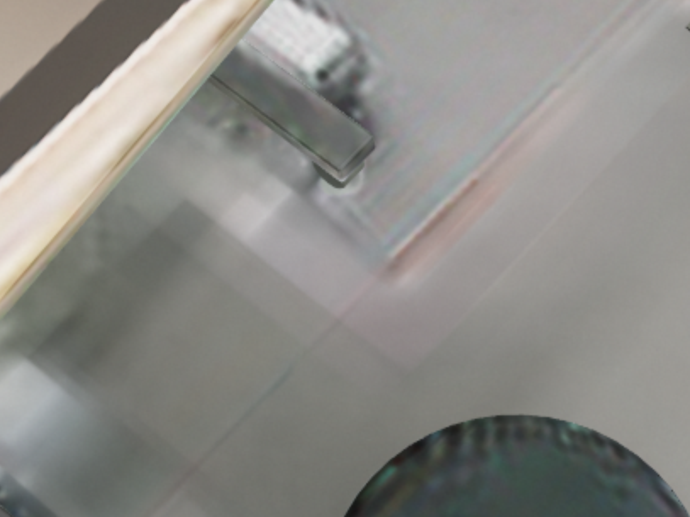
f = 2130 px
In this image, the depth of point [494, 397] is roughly 2.24 metres.
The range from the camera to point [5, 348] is 2.32 metres.
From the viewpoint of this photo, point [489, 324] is 2.28 metres away.
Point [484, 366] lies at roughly 2.26 metres from the camera.
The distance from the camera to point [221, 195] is 2.38 metres.
